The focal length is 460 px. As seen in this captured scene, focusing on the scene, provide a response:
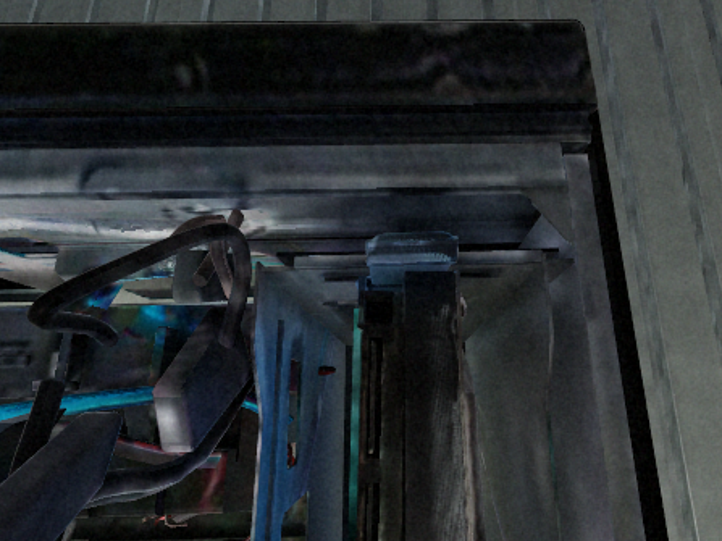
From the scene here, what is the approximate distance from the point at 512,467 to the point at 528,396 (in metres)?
0.03

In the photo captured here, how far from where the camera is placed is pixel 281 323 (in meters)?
0.12

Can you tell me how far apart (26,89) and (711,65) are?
0.37 metres

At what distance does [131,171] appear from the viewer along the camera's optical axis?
98 millimetres

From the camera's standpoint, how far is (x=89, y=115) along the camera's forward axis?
0.10m

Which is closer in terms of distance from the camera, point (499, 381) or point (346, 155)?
point (346, 155)

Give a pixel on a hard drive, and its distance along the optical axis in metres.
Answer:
[415,533], 0.075 metres

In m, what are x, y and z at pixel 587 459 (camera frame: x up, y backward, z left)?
(-0.040, -0.092, -0.048)

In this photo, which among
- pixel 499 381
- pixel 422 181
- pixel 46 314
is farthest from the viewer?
pixel 499 381

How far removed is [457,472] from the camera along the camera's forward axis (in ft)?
0.25

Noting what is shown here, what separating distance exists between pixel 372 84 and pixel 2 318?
14.8 cm

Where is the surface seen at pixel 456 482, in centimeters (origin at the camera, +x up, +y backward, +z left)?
(-3.6, -7.7, -1.7)

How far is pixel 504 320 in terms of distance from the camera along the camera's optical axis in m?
0.14

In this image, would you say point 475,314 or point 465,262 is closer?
point 465,262

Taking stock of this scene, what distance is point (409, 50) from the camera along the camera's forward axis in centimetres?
9.8

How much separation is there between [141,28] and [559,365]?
0.12 meters

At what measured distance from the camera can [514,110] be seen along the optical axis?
3.68 inches

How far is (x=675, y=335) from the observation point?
24.0 cm
